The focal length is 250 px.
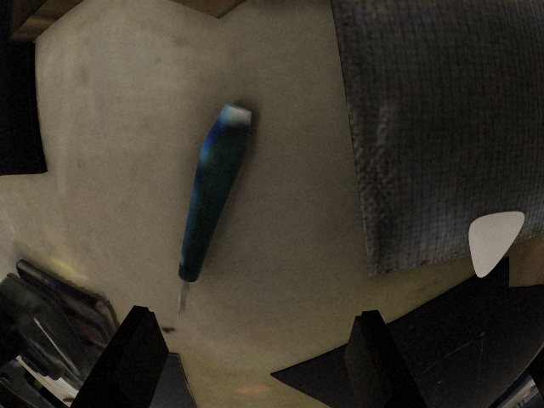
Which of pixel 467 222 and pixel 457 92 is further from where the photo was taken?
pixel 467 222

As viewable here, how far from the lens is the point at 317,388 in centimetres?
17.5

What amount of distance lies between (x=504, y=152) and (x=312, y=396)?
238 mm

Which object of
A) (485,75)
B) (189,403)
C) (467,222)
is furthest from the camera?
(189,403)

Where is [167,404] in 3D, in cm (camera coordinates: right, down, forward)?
(-13.6, 25.9, 23.6)

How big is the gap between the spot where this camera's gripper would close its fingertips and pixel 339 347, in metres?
0.091

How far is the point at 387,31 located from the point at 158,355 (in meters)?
0.160

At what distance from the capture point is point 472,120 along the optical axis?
0.280 feet

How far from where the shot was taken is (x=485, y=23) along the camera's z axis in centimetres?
6.5

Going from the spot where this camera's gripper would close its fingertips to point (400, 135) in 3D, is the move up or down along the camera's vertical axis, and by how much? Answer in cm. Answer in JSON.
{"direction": "up", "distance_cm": 8.3}

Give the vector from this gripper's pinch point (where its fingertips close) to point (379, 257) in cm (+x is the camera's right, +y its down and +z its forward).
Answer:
(6.1, -2.8, 2.6)

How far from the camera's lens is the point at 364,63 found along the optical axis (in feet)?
0.274

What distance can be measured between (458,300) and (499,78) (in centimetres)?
13.4

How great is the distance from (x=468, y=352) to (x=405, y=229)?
171mm

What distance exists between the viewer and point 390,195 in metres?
0.104

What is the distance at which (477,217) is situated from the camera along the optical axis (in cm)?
10.3

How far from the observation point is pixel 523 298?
0.409 feet

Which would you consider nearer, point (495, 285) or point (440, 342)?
point (495, 285)

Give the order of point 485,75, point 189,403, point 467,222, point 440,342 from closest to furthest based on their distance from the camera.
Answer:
point 485,75, point 467,222, point 440,342, point 189,403

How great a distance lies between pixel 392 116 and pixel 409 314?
0.119 meters

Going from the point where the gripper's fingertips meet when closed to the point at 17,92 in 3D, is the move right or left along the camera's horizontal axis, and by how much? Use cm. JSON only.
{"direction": "left", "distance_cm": 15.3}

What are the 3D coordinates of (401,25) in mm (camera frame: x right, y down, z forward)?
(52, -72, 74)

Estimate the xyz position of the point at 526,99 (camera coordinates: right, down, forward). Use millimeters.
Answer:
(131, -54, 75)

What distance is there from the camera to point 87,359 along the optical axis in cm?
18.4

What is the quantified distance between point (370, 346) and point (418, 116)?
90 millimetres

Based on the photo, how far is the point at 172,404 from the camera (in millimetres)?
233

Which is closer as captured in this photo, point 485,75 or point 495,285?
point 485,75
